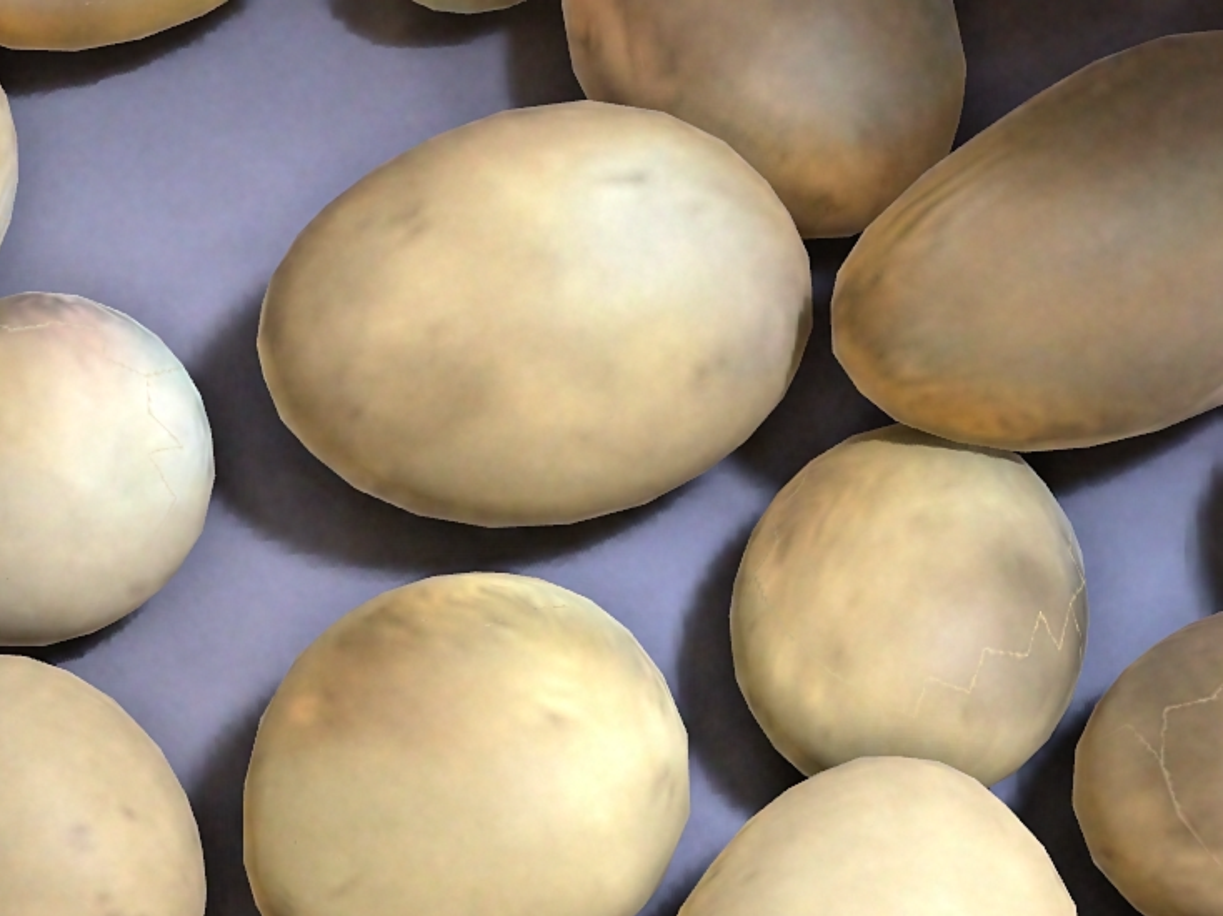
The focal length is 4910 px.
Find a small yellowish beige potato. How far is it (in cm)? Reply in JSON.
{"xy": [900, 562], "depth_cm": 43.5}
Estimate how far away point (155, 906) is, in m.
0.430
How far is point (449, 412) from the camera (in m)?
0.439
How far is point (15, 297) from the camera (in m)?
0.457
